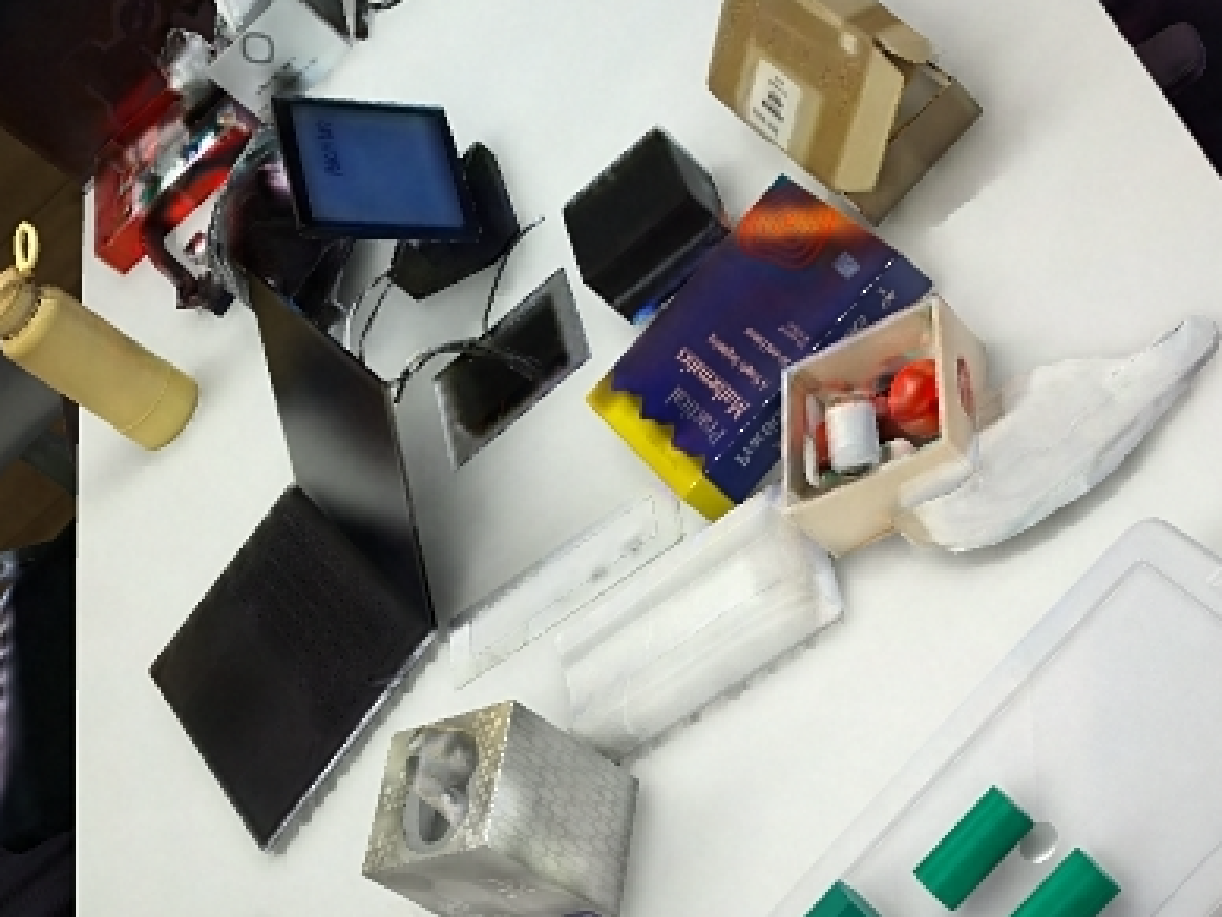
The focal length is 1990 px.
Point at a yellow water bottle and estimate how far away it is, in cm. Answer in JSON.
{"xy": [58, 354], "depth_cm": 203.9}
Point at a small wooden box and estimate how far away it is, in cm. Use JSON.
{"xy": [940, 458], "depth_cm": 128.6}
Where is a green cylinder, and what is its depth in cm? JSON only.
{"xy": [971, 861], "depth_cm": 97.8}
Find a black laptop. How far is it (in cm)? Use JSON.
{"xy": [231, 685], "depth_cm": 177.9}
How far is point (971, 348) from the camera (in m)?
1.365
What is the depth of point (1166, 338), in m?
1.263
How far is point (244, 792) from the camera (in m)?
1.678
